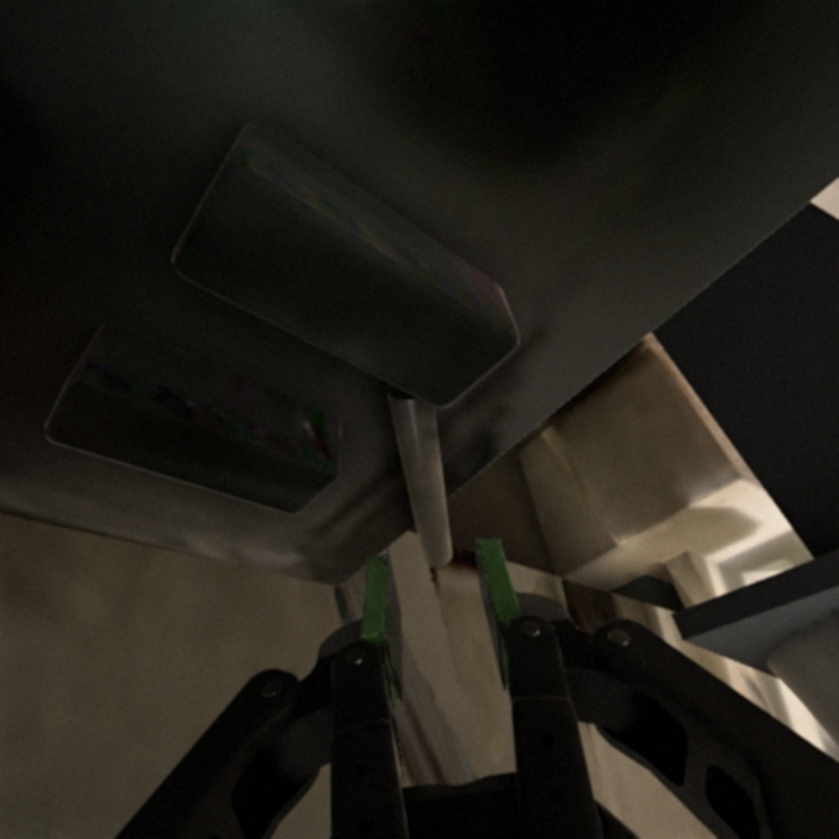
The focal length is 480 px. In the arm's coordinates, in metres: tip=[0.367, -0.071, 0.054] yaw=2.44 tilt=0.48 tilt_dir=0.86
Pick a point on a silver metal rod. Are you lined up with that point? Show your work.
Silver metal rod: pixel (420, 468)
Spot straight below the gripper: (426, 497)
Error right in the picture ≈ -0.001 m
Error up in the picture ≈ 0.018 m
Picture right, in the arm's axes = (cos(yaw), sin(yaw)) = (cos(2.44), sin(2.44)) = (-0.764, 0.645)
Picture up, in the arm's axes = (-sin(yaw), cos(yaw)) = (-0.645, -0.764)
Move = error right × picture right + error up × picture up = -0.001 × (-0.764, 0.645) + 0.018 × (-0.645, -0.764) = (-0.011, -0.014) m
Goal = tip + move = (0.367, -0.071) + (-0.011, -0.014) = (0.356, -0.085) m
Length of the move = √((-0.011)² + (-0.014)²) = 0.018 m
Lined up (within 0.02 m)? 0.018 < 0.02, so yes
